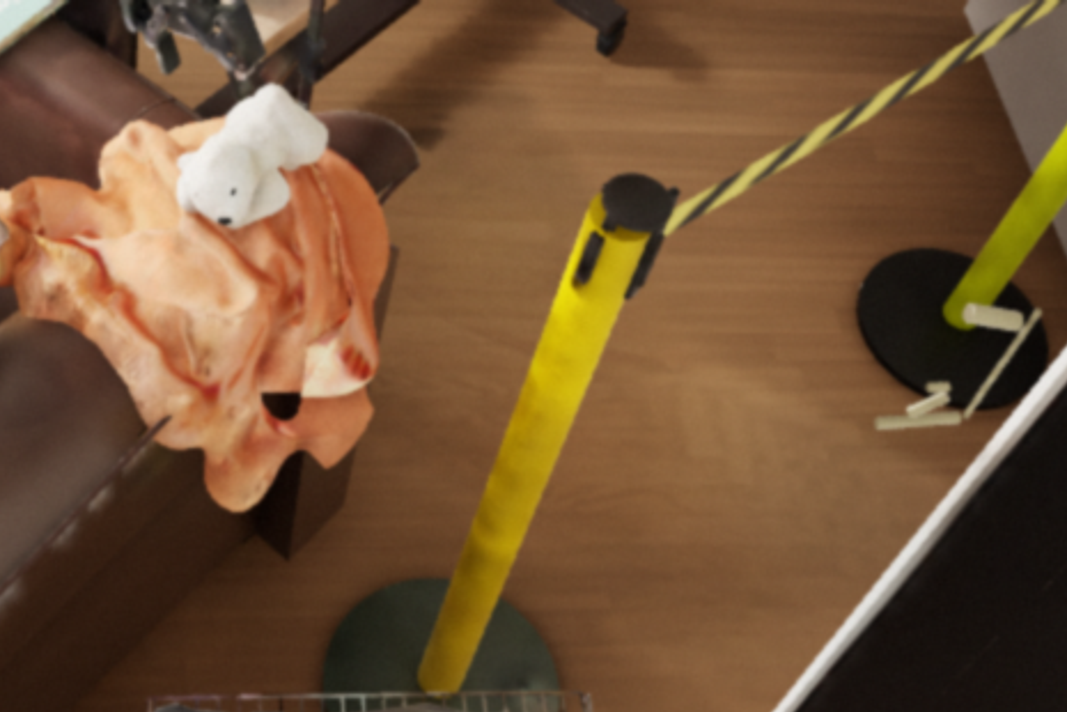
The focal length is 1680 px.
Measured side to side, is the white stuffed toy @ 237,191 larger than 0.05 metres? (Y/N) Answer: Y
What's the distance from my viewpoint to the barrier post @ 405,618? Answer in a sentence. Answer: The depth at the barrier post @ 405,618 is 2.41 metres.
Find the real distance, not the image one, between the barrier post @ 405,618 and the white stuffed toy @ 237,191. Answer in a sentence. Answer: From the barrier post @ 405,618 to the white stuffed toy @ 237,191 it is 0.98 metres.
